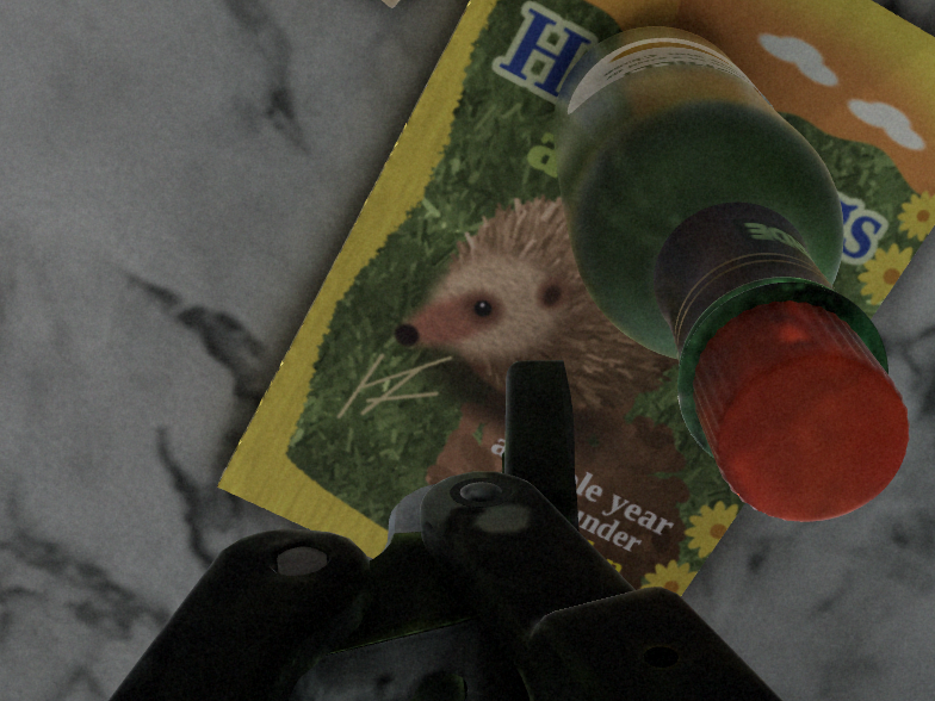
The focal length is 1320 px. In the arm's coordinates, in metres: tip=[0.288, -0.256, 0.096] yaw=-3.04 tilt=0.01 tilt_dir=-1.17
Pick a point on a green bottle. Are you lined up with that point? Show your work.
Green bottle: pixel (654, 138)
Where the gripper would land: (695, 246)
Error right in the picture ≈ -0.008 m
Error up in the picture ≈ 0.022 m
Picture right, in the arm's axes = (cos(yaw), sin(yaw)) = (cos(-3.04), sin(-3.04)) = (-0.995, -0.101)
Picture up, in the arm's axes = (-sin(yaw), cos(yaw)) = (0.101, -0.995)
Move = error right * picture right + error up * picture up = -0.008 * (-0.995, -0.101) + 0.022 * (0.101, -0.995) = (0.010, -0.021) m
Goal = tip + move = (0.288, -0.256) + (0.010, -0.021) = (0.298, -0.277) m
Length of the move = sqrt(0.010^2 + (-0.021)^2) = 0.023 m
Lined up (within 0.02 m)? 0.023 >= 0.02, so no
